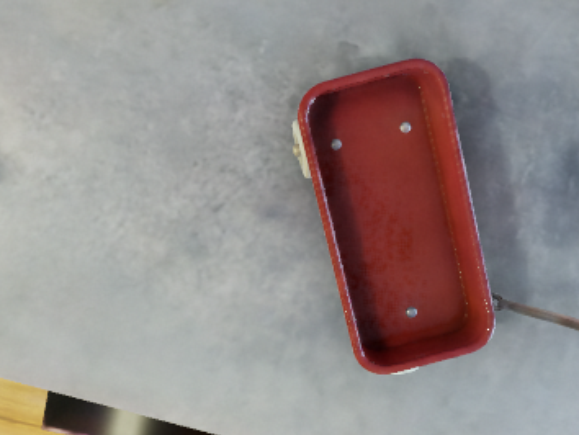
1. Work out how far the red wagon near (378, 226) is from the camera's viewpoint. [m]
0.282m, roughly.
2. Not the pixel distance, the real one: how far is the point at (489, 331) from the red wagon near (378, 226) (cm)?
Roughly 5.2cm.
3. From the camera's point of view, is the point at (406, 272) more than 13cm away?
Yes
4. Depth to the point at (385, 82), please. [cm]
That's 27.7cm.
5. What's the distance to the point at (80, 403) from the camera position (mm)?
It's roughly 943mm from the lens.
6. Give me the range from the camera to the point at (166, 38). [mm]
About 294mm from the camera.
